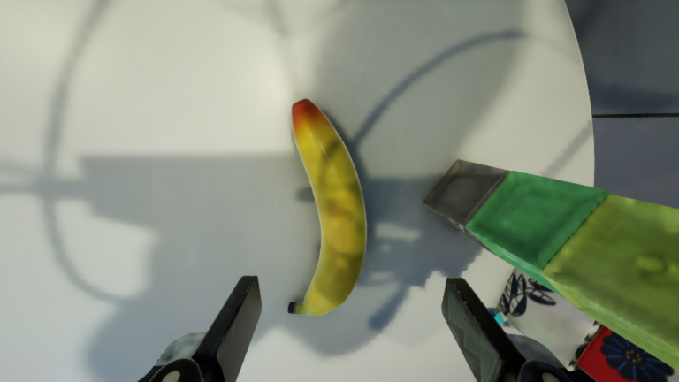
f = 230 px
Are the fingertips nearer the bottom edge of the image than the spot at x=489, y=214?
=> yes
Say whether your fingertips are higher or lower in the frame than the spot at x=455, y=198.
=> lower
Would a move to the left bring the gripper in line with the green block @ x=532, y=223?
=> no
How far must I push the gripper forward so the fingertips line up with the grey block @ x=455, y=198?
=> 8.3 cm
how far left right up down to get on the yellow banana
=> left: 0.5 cm; up: 2.1 cm
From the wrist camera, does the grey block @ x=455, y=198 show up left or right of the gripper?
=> right
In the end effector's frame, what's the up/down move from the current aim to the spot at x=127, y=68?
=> up: 10.2 cm
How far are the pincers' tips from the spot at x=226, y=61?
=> 15.0 cm
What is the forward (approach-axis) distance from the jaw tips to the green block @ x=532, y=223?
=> 2.7 cm
